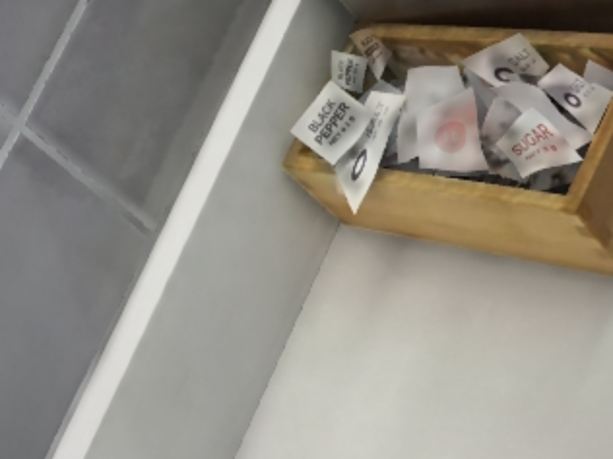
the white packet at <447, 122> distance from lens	658 millimetres.
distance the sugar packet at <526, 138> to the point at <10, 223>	235 millimetres.
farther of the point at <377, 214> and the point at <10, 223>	The point at <377, 214>.
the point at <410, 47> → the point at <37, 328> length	240 millimetres.
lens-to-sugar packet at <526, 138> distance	623 millimetres.
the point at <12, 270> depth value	606 millimetres.
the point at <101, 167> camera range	640 millimetres.
